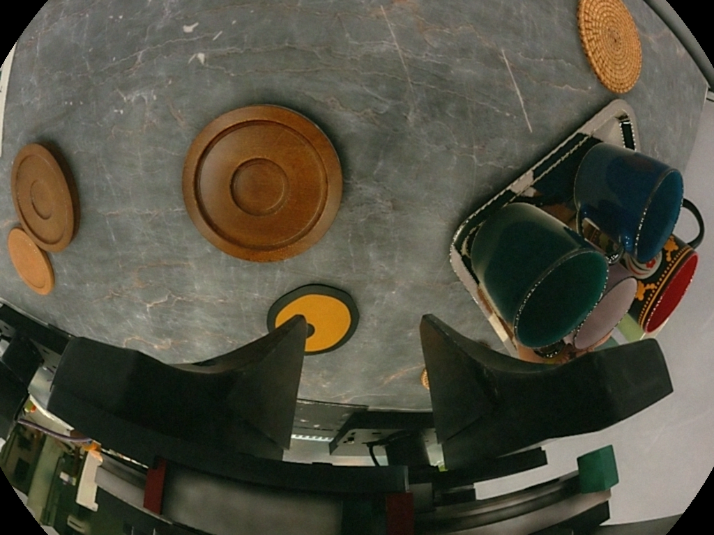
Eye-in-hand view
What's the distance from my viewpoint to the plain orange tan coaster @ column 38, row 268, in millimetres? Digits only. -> 168
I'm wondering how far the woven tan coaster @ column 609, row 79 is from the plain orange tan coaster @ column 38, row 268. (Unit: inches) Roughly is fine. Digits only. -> 24
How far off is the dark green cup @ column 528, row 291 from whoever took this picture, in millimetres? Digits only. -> 147
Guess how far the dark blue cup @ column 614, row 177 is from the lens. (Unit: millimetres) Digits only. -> 149
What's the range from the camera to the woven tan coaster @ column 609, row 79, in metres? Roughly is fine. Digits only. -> 0.14
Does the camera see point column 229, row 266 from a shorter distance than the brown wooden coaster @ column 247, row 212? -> No
